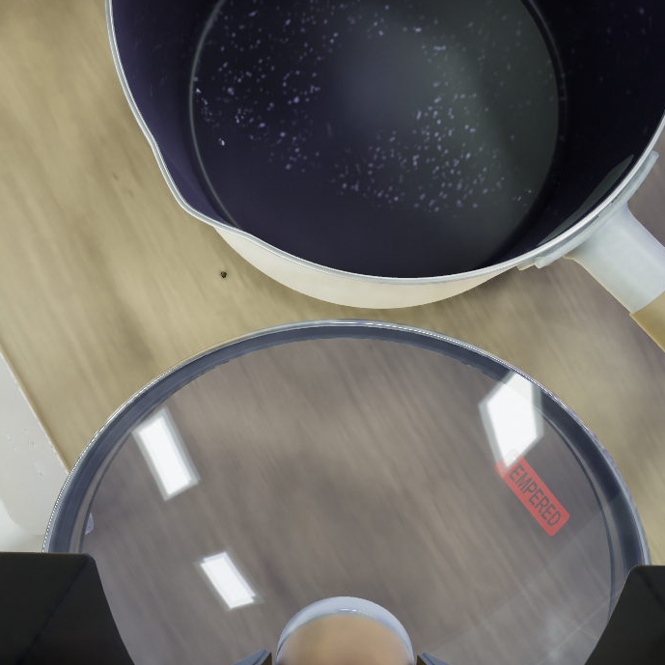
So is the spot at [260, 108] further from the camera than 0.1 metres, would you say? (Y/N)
Y
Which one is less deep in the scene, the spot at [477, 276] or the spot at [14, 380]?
spot at [477, 276]
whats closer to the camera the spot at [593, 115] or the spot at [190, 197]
spot at [190, 197]
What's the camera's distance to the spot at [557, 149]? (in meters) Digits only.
0.244
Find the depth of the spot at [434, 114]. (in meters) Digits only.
0.244
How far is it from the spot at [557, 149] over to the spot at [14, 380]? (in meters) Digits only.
0.233
